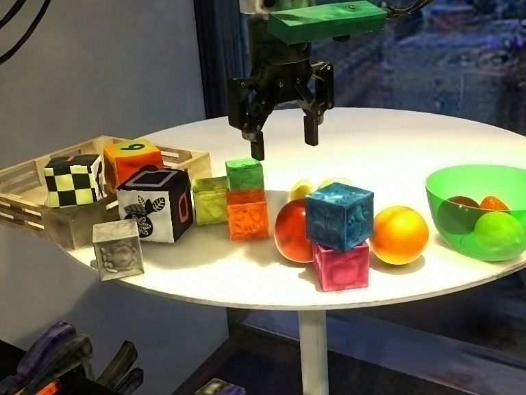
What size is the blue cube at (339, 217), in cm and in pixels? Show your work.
True size ~ 7.6 cm
Edge pixels: (305, 217), (373, 217)
Size in the image = 373 - 305 = 68 px
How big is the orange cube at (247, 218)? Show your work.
True size ~ 7.4 cm
Edge pixels: (245, 189), (250, 239)
Size in the image = sqrt((250 - 245)**2 + (239 - 189)**2) = 50 px
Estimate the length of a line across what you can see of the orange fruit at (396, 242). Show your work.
True size ~ 6.9 cm
Edge pixels: (391, 263), (407, 207)
Size in the image = sqrt((407 - 391)**2 + (263 - 207)**2) = 58 px
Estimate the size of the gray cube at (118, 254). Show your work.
True size ~ 7.4 cm
Edge pixels: (112, 221), (122, 277)
Size in the image = sqrt((122 - 112)**2 + (277 - 221)**2) = 57 px
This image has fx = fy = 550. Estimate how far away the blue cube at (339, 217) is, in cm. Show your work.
Distance = focal length * true size / size in the image = 550 * 7.6 / 68 = 61.5 cm
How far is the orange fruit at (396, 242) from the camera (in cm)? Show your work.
Distance = focal length * true size / size in the image = 550 * 6.9 / 58 = 65.4 cm
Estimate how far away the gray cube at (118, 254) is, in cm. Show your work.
Distance = focal length * true size / size in the image = 550 * 7.4 / 57 = 71.4 cm
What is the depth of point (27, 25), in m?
1.299
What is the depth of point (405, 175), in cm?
93.6
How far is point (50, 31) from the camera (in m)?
1.354
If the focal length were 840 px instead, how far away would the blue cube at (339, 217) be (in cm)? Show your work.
Distance = focal length * true size / size in the image = 840 * 7.6 / 68 = 93.9 cm
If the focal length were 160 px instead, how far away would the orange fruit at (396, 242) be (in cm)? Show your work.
Distance = focal length * true size / size in the image = 160 * 6.9 / 58 = 19.0 cm
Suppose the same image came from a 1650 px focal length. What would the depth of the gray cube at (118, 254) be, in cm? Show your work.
Distance = focal length * true size / size in the image = 1650 * 7.4 / 57 = 214.2 cm
